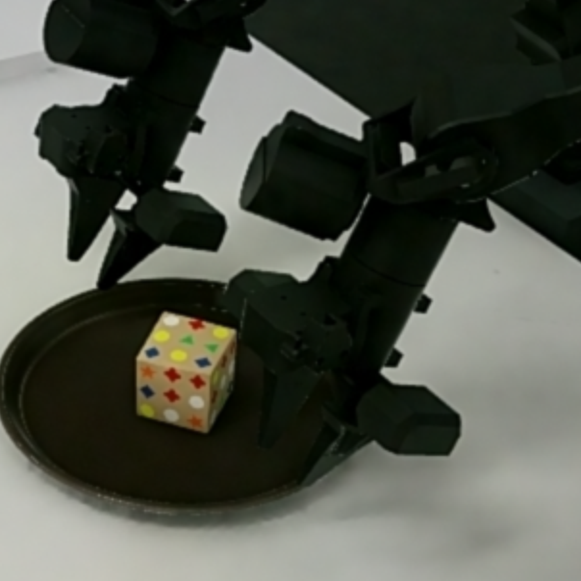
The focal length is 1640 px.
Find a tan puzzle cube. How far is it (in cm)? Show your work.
Position in the image: (168, 374)
Endpoints: (171, 422), (199, 319)
Apparent span = √((199 − 171)² + (422 − 319)²) = 107 px
Real span ≈ 7.7 cm
Depth = focal length × real span ÷ apparent span = 1640 × 7.7 ÷ 107 = 118.0 cm
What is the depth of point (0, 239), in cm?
138.1
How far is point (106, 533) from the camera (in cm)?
110.5
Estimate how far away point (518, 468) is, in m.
1.157
